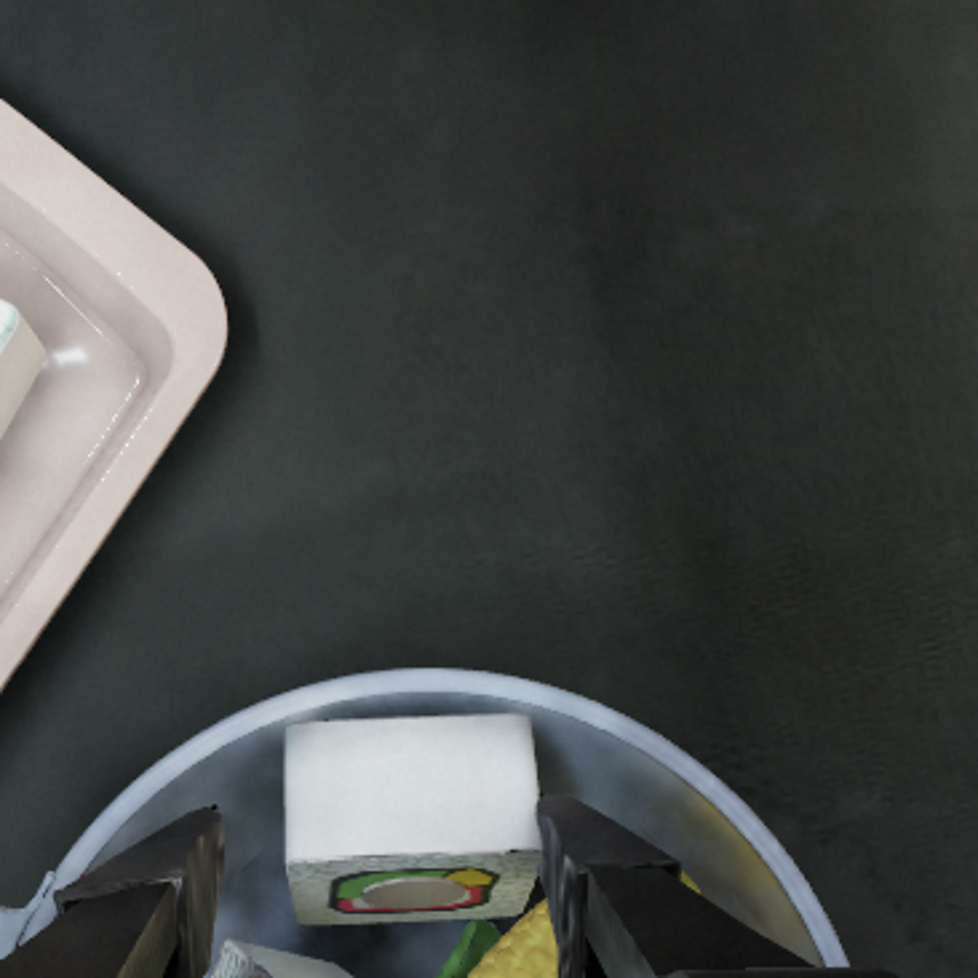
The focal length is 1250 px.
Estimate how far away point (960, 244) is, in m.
0.250
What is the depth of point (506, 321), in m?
0.242
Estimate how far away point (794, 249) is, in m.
0.248
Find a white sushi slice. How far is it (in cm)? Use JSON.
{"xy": [415, 786], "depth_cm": 18.0}
